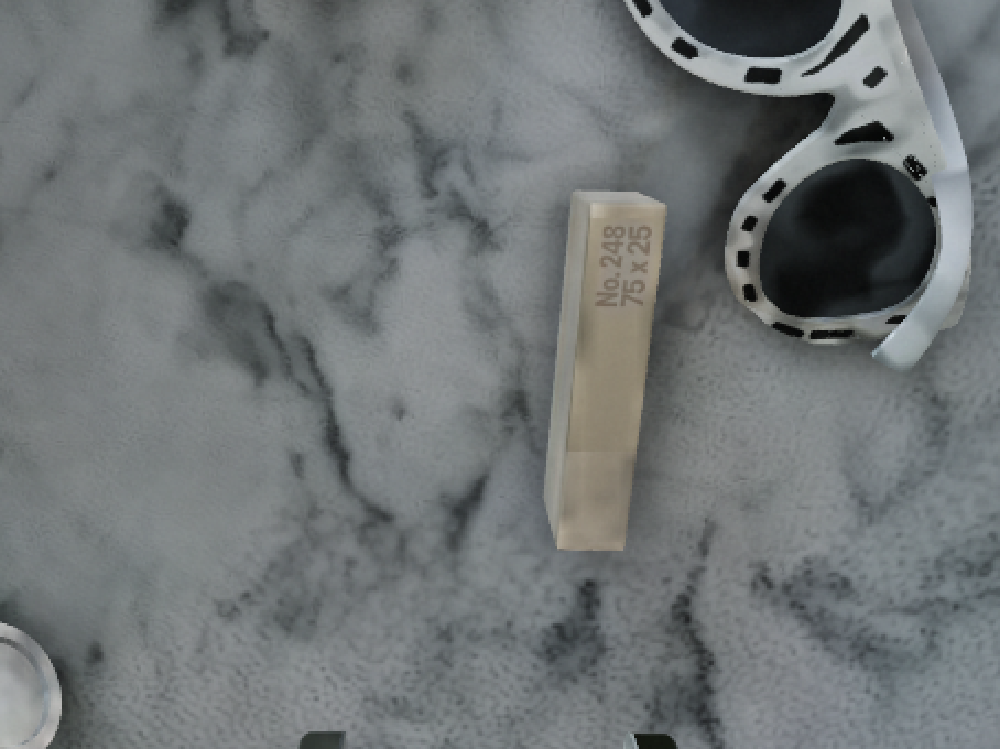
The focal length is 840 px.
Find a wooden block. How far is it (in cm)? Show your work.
Position in the image: (584, 494)
Endpoints: (584, 550), (620, 191)
Size in the image = sqrt((620 - 584)^2 + (550 - 191)^2) = 361 px
True size ≈ 7.6 cm
Depth = focal length * true size / size in the image = 840 * 7.6 / 361 = 17.7 cm
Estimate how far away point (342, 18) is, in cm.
17.4
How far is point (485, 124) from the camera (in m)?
0.180
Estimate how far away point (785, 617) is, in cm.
21.6
